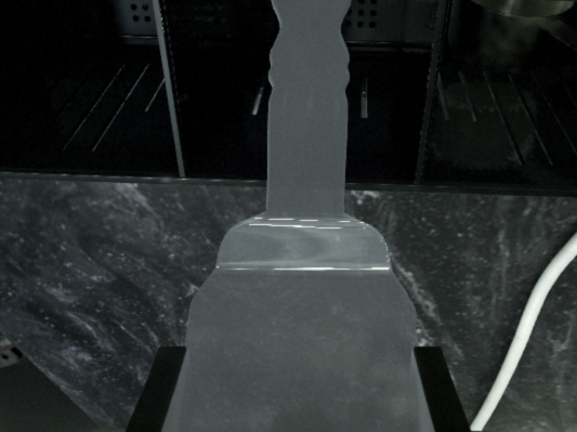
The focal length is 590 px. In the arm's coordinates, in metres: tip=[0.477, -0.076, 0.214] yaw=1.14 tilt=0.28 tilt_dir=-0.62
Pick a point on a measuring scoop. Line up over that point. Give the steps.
Measuring scoop: pixel (528, 23)
Going straight down, the gripper lands at: (324, 85)
Offset right in the picture ~ 0.072 m
Offset up in the picture ~ 0.050 m
Picture right, in the arm's axes = (cos(yaw), sin(yaw)) = (cos(1.14), sin(1.14)) = (0.418, 0.909)
Picture up, in the arm's axes = (-sin(yaw), cos(yaw)) = (-0.909, 0.418)
Move = offset right * picture right + offset up * picture up = 0.072 * (0.418, 0.909) + 0.050 * (-0.909, 0.418) = (-0.015, 0.086) m
Goal = tip + move = (0.477, -0.076) + (-0.015, 0.086) = (0.462, 0.010) m
Length of the move = sqrt((-0.015)**2 + 0.086**2) = 0.087 m
Lined up before the move (within 0.02 m)? 0.087 >= 0.02, so no
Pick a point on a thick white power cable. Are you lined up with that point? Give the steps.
Thick white power cable: pixel (533, 306)
Going straight down, the gripper lands at: (324, 85)
Offset right in the picture ~ 0.129 m
Offset up in the picture ~ -0.142 m
Picture right, in the arm's axes = (cos(yaw), sin(yaw)) = (cos(1.14), sin(1.14)) = (0.418, 0.909)
Picture up, in the arm's axes = (-sin(yaw), cos(yaw)) = (-0.909, 0.418)
Move = offset right * picture right + offset up * picture up = 0.129 * (0.418, 0.909) + (-0.142) * (-0.909, 0.418) = (0.183, 0.058) m
Goal = tip + move = (0.477, -0.076) + (0.183, 0.058) = (0.660, -0.018) m
Length of the move = sqrt(0.183**2 + 0.058**2) = 0.192 m
Lined up (within 0.02 m)? 0.192 >= 0.02, so no
